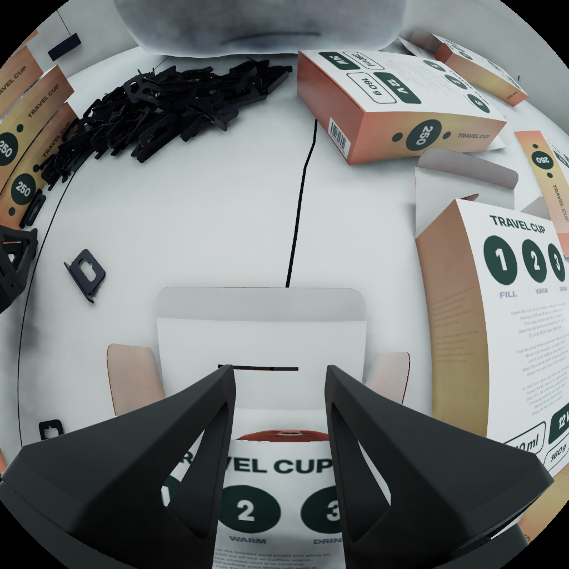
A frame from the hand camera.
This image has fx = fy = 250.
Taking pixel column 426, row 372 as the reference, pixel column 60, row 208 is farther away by 1.6 in.
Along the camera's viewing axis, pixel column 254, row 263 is 6.0 in out.
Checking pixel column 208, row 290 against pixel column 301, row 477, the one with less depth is pixel column 301, row 477.
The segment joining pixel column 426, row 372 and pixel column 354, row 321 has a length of 2.6 in.
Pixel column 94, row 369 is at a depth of 5.2 in.
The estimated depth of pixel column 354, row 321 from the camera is 4.9 in.
